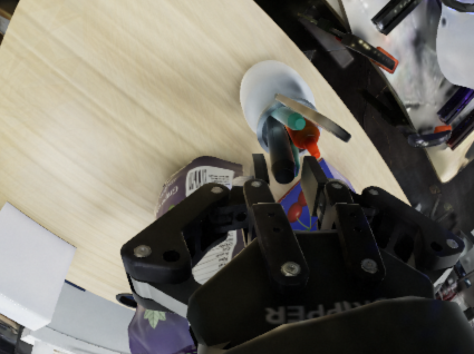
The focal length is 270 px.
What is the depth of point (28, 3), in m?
0.209
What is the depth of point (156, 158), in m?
0.329
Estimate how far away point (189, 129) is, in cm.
30.8
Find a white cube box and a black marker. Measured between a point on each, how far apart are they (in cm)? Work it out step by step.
White cube box: at (10, 277), depth ≈ 29.6 cm
Black marker: at (283, 175), depth ≈ 16.9 cm
Offset across the image ≈ 42.9 cm
Depth offset = 29.6 - 16.9 = 12.7 cm
Straight-line distance = √(offset across the image² + depth offset²) = √(42.9² + 12.7²) = 44.7 cm
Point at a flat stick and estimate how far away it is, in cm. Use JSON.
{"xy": [290, 104], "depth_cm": 15.8}
